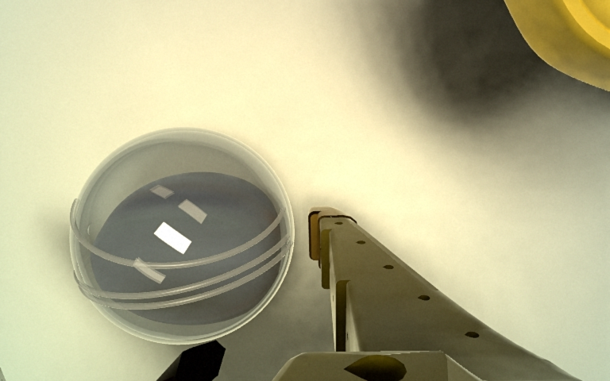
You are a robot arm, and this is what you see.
Query: Approach-axis distance from fingertips to the spot at (106,31), please. Roughly is fine. Reply in plain English.
Result: 4 centimetres along the approach axis.
Query: Give the distance from the end effector fingertips to the spot at (324,0). Roughly is fine. Reply in plain English.
Result: Around 6 centimetres, I'd say.
Query: Is the robot's tool lined up with the spot at (408,225), allowing 3 centimetres of error? Return a boolean.
Result: false
